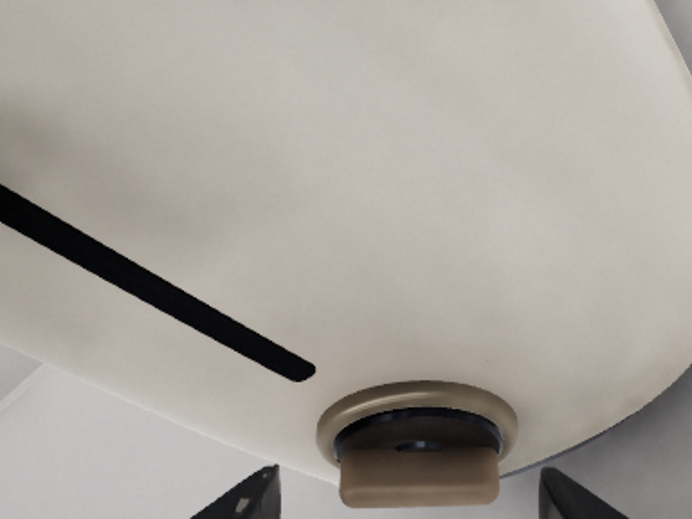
how far apart the spot at pixel (582, 74) and the spot at pixel (397, 94)
Measure in m. Leave out the unit. 0.038
Estimate how far from the lens the spot at pixel (409, 379) is. Measure in m. Leave out the unit. 0.115
Estimate depth: the spot at pixel (397, 94). Measure in m. Leave out the unit. 0.083
how far apart the spot at pixel (471, 375) and the spot at pixel (45, 254)
Measure in m. Leave out the unit. 0.071
What is the distance between the camera and the spot at pixel (45, 254)? Measure in m. Leave out the unit. 0.097
How much farther from the viewer is the spot at pixel (471, 375) than the spot at pixel (166, 92)? Measure in m. Leave out the unit. 0.037
Determine whether the spot at pixel (582, 74) or the spot at pixel (390, 74) is closer to the camera. spot at pixel (390, 74)
